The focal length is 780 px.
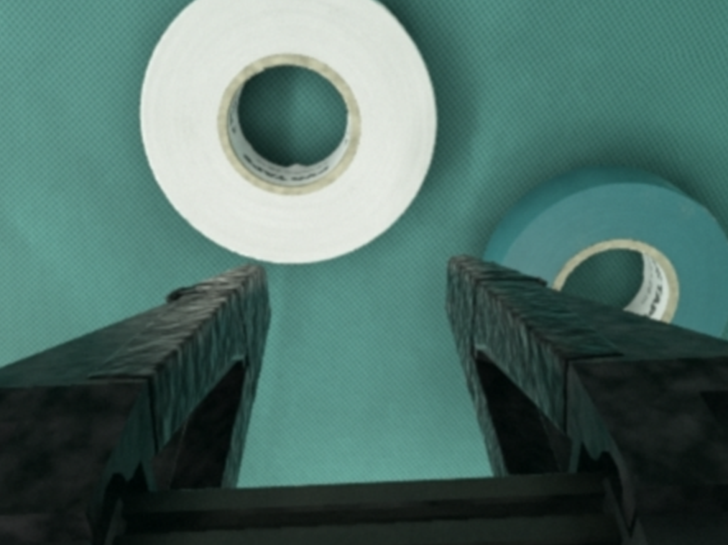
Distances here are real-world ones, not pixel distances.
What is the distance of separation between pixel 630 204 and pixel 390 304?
7.8cm

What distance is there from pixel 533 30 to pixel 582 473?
0.151 meters

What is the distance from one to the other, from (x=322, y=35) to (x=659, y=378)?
0.433 ft

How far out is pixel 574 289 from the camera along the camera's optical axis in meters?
0.244

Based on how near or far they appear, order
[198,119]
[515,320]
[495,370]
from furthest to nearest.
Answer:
1. [198,119]
2. [495,370]
3. [515,320]

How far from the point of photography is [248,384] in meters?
0.151

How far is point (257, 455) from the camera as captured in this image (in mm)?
264

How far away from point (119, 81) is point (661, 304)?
0.168 meters

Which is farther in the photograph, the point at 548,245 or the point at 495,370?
the point at 548,245

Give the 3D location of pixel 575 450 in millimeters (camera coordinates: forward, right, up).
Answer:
(96, 26, -22)

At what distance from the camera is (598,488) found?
3.67 inches

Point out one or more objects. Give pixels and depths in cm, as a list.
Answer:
- white tape (181,104): 19.8 cm

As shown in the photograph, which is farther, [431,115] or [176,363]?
[431,115]

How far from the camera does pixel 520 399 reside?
14.4cm

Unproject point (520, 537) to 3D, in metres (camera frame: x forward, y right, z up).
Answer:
(0.088, 0.018, -0.030)

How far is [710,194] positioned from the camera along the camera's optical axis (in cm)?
23.3

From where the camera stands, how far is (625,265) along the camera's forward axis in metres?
0.241

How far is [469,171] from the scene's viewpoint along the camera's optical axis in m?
0.228
